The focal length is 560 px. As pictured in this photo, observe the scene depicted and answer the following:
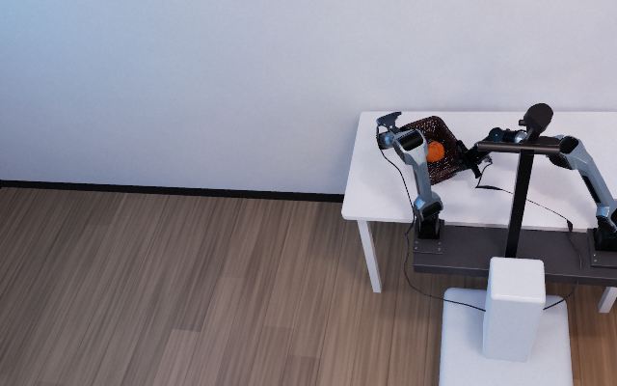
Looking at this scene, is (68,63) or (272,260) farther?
(272,260)

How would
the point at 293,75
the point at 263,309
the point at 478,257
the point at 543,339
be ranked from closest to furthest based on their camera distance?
1. the point at 478,257
2. the point at 543,339
3. the point at 293,75
4. the point at 263,309

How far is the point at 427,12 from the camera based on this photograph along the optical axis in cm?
213.7

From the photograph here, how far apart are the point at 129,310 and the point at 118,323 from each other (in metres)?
0.09

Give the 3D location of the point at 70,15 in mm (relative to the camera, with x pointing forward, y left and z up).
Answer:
(2509, 1062, 791)

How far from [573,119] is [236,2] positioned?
1.48m

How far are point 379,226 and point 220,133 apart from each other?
100.5cm

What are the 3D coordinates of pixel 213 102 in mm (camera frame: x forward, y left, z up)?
(2794, 472, 449)

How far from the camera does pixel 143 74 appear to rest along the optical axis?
272.9 centimetres

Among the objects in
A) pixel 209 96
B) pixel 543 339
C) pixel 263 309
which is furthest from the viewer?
pixel 263 309

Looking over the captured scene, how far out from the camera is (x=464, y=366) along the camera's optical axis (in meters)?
2.25

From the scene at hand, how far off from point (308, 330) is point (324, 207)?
2.470 ft

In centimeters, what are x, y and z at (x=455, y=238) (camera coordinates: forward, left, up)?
(210.6, -55.1, -17.2)

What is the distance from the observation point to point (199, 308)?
3.03m

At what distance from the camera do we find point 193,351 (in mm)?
2881

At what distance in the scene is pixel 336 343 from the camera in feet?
9.05

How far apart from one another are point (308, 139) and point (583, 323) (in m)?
1.57

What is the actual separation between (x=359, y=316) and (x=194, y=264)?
1.01 metres

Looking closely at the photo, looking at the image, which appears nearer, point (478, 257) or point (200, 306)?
point (478, 257)

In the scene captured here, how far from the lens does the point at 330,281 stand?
9.743 ft

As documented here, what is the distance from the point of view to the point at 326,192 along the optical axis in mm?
3231

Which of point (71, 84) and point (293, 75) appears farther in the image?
point (71, 84)

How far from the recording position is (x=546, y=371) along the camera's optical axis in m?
2.17
